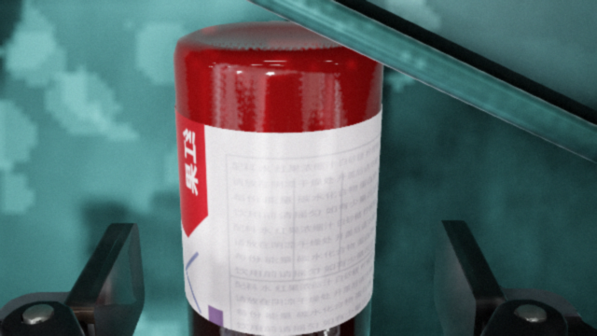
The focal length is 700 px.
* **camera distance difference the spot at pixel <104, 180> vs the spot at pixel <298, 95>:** 0.05 m
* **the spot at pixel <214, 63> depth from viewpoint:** 0.13 m
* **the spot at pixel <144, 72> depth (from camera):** 0.17 m
